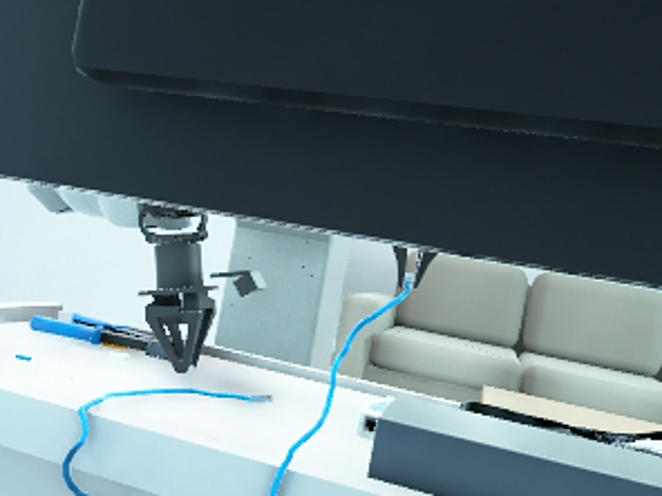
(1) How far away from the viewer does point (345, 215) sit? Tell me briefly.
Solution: Along the camera's viewing axis, point (345, 215) is 380 mm out.
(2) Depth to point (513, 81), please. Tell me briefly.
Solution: From the lens, point (513, 81) is about 327 mm away.
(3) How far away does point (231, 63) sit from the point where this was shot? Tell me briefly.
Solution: The scene depth at point (231, 63) is 364 mm.
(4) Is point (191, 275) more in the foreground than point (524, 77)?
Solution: No
